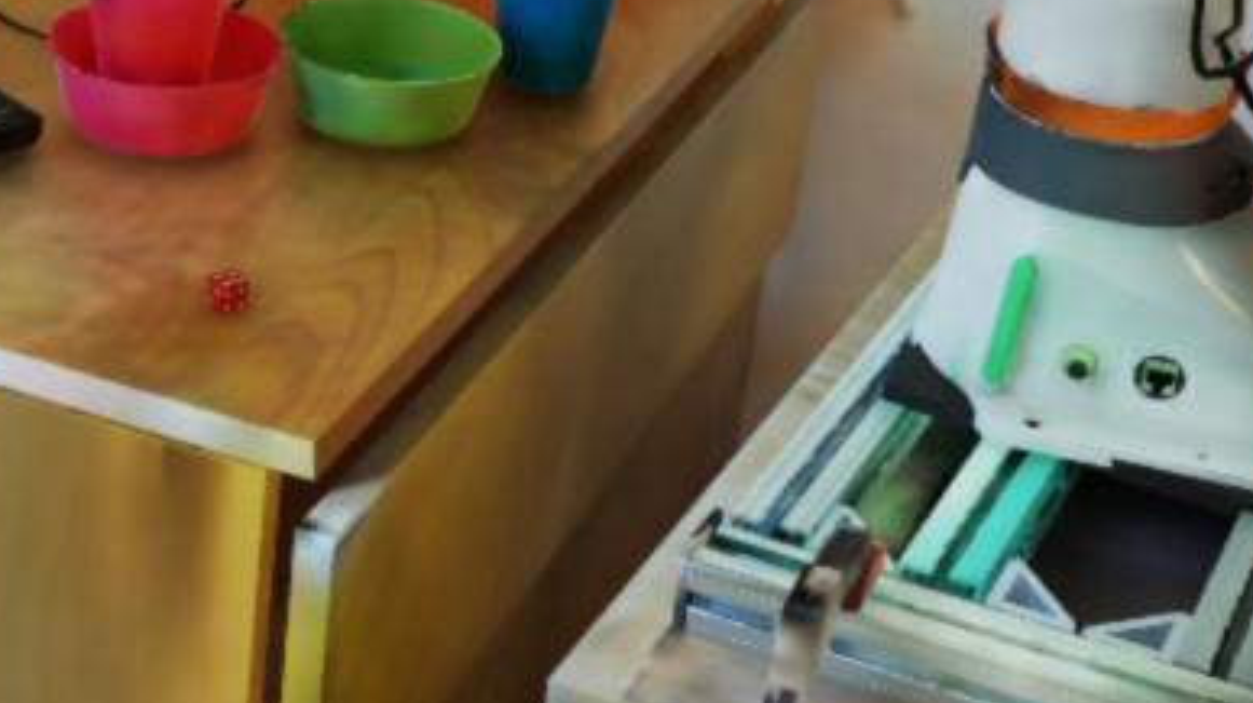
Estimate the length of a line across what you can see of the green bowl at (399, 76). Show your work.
Real size ~ 10.6 cm
Edge pixels: (288, 69), (491, 69)
Size in the image = 491 - 288 = 203 px
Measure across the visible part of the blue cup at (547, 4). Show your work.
Real size ~ 6.6 cm
Edge pixels: (496, 4), (614, 4)
Size in the image = 614 - 496 = 118 px
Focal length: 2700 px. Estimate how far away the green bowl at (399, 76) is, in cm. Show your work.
Distance = focal length * real size / size in the image = 2700 * 10.6 / 203 = 141.0 cm
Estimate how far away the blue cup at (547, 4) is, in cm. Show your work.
Distance = focal length * real size / size in the image = 2700 * 6.6 / 118 = 151.0 cm
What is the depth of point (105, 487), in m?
1.211
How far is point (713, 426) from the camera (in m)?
1.962
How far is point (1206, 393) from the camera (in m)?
1.230
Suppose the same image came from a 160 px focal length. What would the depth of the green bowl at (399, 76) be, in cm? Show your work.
Distance = focal length * real size / size in the image = 160 * 10.6 / 203 = 8.4 cm
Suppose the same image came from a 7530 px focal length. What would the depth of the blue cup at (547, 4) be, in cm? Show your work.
Distance = focal length * real size / size in the image = 7530 * 6.6 / 118 = 421.2 cm
